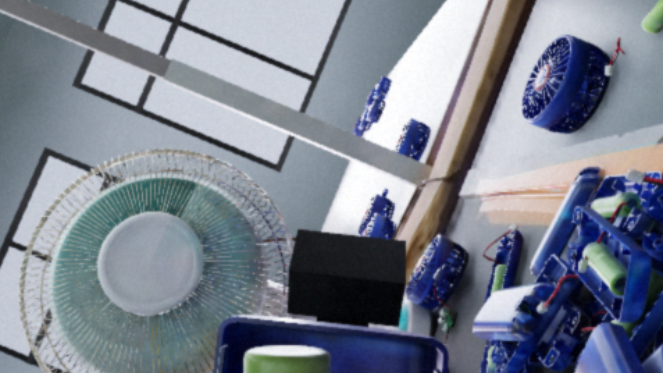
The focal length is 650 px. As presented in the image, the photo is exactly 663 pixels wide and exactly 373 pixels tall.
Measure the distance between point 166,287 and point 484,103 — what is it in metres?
0.498

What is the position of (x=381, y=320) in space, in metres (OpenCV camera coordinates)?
(0.019, 0.050, 0.244)

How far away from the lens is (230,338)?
127 millimetres

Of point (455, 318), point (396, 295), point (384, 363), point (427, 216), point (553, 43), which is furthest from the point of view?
point (427, 216)

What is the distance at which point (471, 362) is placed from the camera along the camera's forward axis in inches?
25.62

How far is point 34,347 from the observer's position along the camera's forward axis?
31.00 inches

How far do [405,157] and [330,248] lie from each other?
2.555 ft

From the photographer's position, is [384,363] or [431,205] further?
[431,205]

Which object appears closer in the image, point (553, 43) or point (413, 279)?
point (553, 43)

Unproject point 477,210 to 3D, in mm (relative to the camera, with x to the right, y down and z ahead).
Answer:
(184, 31, 831)

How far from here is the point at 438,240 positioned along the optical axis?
2.527 feet

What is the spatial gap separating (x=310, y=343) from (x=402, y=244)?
0.123 m

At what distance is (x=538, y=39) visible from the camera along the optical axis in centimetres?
85.9

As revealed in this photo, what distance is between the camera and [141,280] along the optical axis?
75.6 centimetres

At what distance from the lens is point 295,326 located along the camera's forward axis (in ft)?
0.395

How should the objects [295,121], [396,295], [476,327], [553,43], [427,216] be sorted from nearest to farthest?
[396,295] < [476,327] < [553,43] < [427,216] < [295,121]

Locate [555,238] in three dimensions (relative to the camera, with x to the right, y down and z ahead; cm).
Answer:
(16.8, 3.9, 49.8)

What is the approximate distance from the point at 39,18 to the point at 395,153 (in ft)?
1.931

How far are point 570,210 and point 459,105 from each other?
536mm

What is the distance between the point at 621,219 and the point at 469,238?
0.391 meters

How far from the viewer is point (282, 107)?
100.1cm

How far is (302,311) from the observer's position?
0.245 metres

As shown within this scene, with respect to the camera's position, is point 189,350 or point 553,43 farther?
point 189,350
